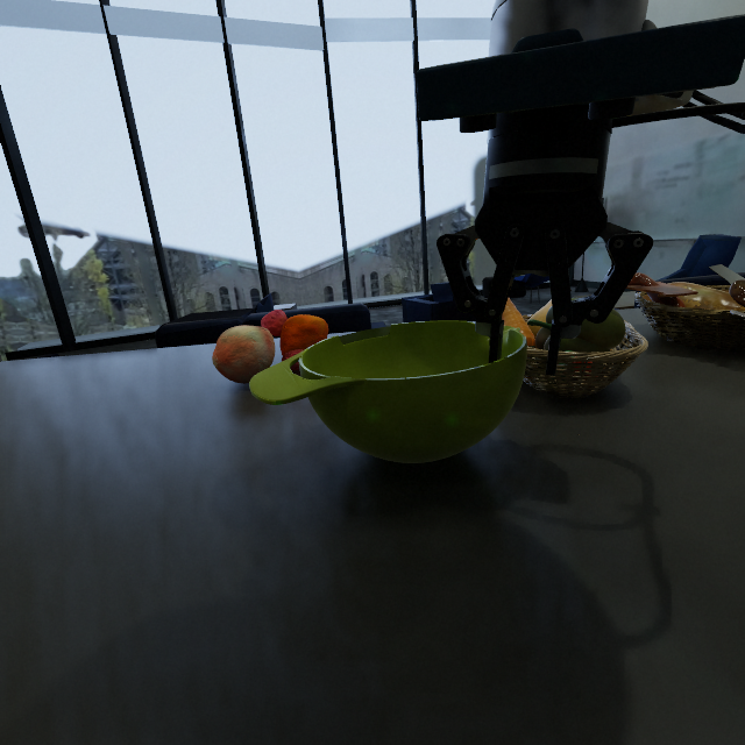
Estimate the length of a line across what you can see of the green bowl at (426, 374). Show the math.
Actual size ≈ 19.0 cm
Edges: (250, 392), (518, 392)
Apparent size = 518 − 250 = 268 px
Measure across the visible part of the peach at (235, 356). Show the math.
Actual size ≈ 8.7 cm
Edges: (217, 370), (269, 332)
Apparent size = √((269 − 217)² + (370 − 332)²) = 64 px
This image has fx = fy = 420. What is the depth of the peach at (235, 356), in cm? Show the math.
Distance = focal length × actual size / apparent size = 420 × 8.7 / 64 = 57.1 cm
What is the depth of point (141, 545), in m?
0.281
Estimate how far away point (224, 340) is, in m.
0.564
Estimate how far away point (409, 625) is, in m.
0.205
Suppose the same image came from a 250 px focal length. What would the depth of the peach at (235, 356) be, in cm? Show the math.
Distance = focal length × actual size / apparent size = 250 × 8.7 / 64 = 34.0 cm
